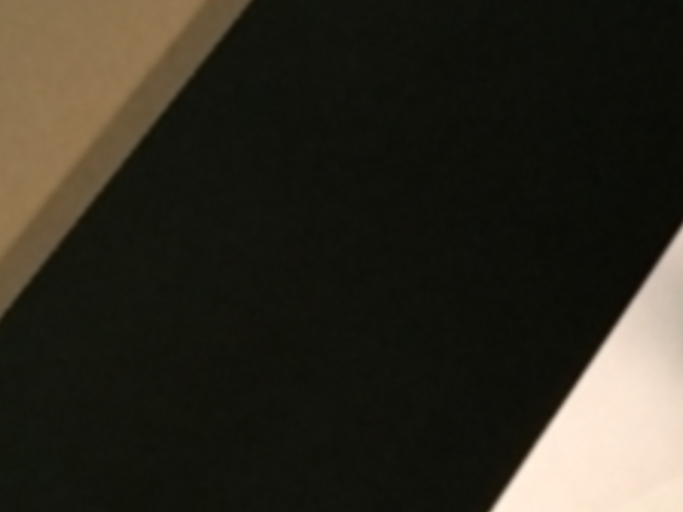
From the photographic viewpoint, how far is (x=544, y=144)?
59.87 inches

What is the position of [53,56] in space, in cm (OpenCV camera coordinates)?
(-6.7, -4.7, 80.7)

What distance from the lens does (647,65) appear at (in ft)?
5.063

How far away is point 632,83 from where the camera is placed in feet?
5.045

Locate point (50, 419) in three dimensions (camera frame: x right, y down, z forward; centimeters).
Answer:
(-12.3, 6.9, 145.2)

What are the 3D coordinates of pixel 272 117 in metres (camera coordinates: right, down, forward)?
(-0.031, -0.062, 1.538)

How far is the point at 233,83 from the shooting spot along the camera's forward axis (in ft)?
5.084

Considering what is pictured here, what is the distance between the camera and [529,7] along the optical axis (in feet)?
5.138

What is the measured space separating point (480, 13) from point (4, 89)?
2.559ft

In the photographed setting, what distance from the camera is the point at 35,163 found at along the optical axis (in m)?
0.789

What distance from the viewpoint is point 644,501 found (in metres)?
0.838

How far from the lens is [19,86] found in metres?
0.802

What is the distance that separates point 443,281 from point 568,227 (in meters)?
0.061

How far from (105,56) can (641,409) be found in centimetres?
16.3

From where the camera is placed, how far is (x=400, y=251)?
4.894 ft

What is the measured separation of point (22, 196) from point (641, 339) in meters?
0.173
